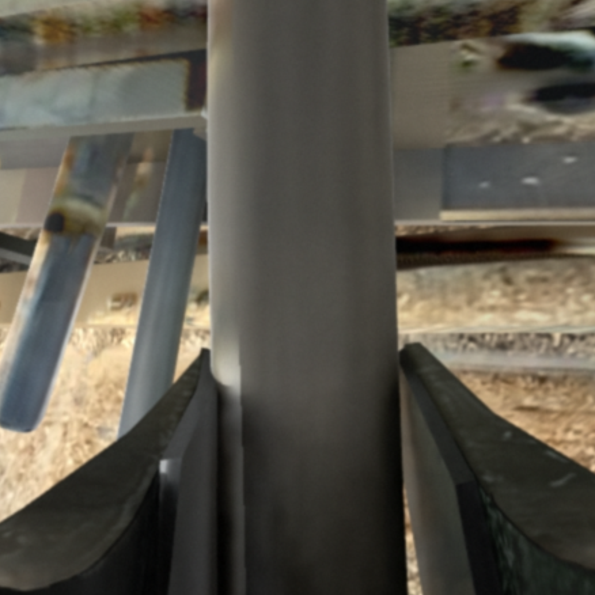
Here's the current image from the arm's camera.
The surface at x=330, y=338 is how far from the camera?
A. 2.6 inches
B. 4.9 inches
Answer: B.
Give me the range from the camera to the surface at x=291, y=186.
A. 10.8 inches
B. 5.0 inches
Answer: B.
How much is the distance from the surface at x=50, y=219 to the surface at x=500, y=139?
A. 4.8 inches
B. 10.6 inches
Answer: B.
